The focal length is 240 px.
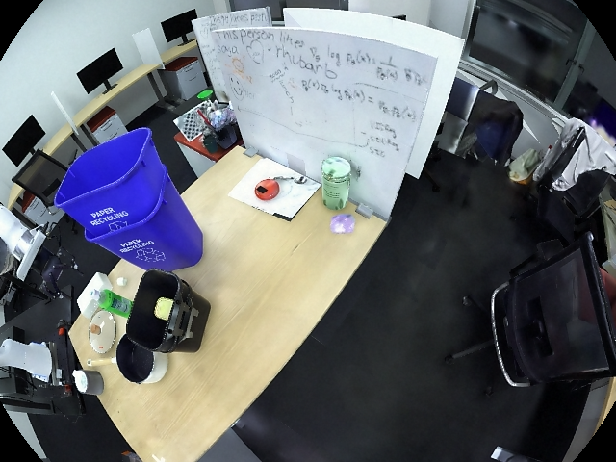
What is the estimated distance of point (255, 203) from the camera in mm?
841

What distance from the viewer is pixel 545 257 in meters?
0.748

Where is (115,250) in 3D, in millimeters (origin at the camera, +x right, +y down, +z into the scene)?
(-541, 55, 528)

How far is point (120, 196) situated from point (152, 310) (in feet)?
1.011

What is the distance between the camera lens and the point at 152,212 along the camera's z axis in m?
0.470

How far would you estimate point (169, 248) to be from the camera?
0.598 m

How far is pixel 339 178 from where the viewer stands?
67.2 cm

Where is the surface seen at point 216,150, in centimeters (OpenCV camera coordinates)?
(-53.2, -46.5, 128.1)

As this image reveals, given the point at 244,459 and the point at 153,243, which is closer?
the point at 153,243

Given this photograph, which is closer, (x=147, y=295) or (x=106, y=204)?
(x=106, y=204)

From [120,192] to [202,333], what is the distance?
1.425 ft

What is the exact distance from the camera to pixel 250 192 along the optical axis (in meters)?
0.872

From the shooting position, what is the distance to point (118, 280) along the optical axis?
0.690 meters

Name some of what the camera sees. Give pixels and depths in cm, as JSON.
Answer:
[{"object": "red disc", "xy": [270, 190], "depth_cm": 84.3}, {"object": "blue recycling bin", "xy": [128, 177], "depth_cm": 37.8}, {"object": "light green patterned container", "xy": [334, 176], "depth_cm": 66.7}, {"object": "black bin", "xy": [165, 334], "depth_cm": 42.3}]

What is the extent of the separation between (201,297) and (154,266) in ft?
0.736

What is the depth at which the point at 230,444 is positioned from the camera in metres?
0.853

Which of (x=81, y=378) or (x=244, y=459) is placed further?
(x=244, y=459)

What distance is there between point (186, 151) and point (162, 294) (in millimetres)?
1291
